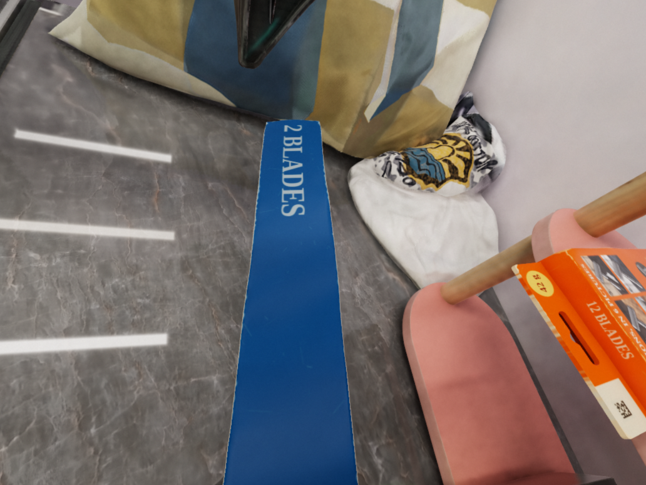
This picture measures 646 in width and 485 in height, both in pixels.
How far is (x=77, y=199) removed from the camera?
0.29 m

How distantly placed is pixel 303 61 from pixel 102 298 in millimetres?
400

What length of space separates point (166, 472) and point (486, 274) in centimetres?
37.4

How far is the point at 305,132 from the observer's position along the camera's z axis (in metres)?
0.17

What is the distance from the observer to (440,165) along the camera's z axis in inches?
20.40

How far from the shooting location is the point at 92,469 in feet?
0.63

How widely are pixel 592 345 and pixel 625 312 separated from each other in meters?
0.03

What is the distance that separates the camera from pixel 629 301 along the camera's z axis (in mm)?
194

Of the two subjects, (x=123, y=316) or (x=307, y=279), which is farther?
(x=123, y=316)

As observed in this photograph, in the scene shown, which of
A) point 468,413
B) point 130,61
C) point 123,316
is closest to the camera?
point 123,316

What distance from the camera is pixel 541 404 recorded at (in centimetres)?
38.6

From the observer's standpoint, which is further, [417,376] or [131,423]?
[417,376]

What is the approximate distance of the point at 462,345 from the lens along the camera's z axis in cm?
38.2

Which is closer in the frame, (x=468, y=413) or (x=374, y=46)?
(x=468, y=413)

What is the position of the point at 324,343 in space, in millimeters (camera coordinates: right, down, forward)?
(0, 31, 88)

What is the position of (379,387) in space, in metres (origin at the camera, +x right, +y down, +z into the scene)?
(0.062, 0.164, 0.331)

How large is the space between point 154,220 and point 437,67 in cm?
45.9

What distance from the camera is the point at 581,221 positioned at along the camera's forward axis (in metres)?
0.29

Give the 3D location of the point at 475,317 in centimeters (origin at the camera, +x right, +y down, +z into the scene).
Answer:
(20.5, 10.4, 42.1)

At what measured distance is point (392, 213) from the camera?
0.47 metres

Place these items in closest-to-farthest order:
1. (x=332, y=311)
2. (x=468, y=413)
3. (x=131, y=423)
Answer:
(x=332, y=311)
(x=131, y=423)
(x=468, y=413)

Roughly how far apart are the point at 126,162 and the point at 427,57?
1.427 ft

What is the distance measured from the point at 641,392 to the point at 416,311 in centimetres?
21.9
